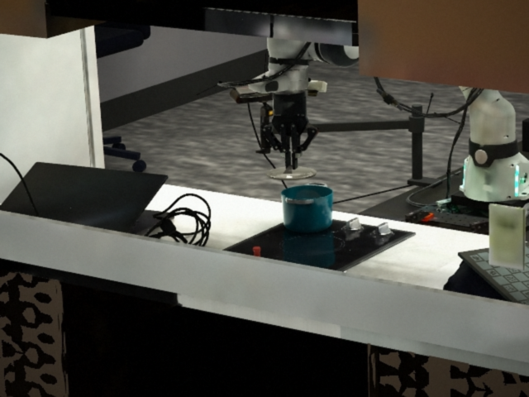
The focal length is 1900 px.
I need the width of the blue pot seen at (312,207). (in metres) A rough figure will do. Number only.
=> 0.1
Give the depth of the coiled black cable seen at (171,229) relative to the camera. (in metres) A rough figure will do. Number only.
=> 4.1
